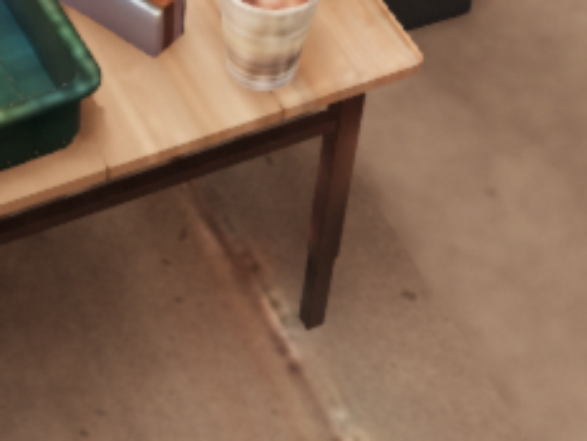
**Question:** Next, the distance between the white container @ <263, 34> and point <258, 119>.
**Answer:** 8 centimeters

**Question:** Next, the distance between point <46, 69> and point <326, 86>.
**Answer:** 23 centimeters

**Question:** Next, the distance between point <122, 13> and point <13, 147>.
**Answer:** 17 centimeters

